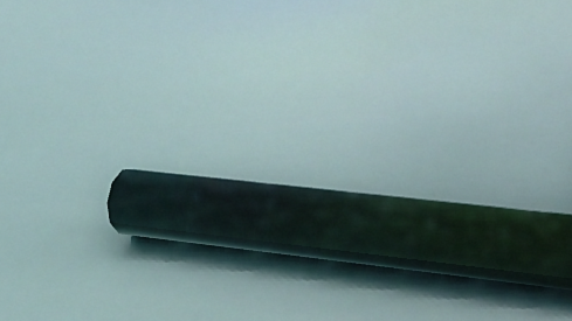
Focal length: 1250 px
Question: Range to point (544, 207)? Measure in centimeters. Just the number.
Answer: 24.4

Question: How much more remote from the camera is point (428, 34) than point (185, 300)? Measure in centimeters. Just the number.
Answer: 6.2

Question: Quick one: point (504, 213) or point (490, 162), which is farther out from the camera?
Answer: point (490, 162)

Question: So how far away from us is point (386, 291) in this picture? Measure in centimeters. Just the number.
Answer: 23.4

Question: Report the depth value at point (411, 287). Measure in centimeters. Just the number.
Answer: 23.3

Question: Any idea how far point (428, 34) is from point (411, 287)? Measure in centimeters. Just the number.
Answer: 9.3

